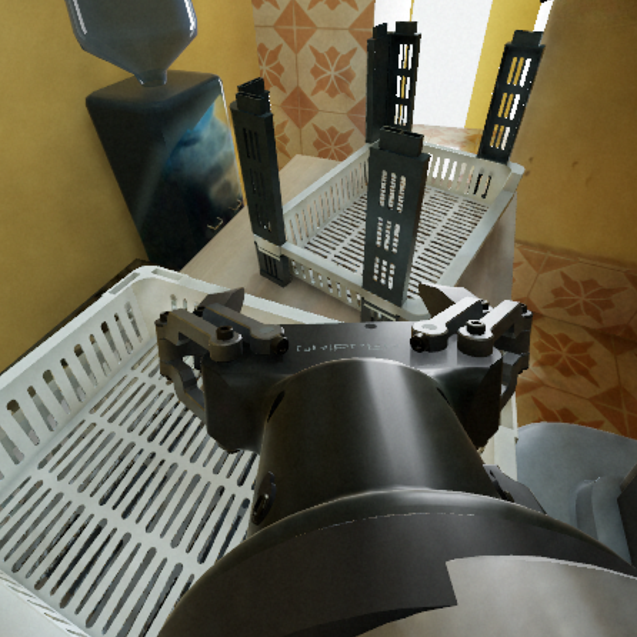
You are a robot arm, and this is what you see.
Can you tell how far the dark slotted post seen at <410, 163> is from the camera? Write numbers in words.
three hundred sixteen millimetres

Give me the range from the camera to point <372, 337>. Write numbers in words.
one hundred thirty-four millimetres

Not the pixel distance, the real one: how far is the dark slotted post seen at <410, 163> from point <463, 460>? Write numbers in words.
three hundred one millimetres

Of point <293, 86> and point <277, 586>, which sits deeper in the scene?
point <293, 86>

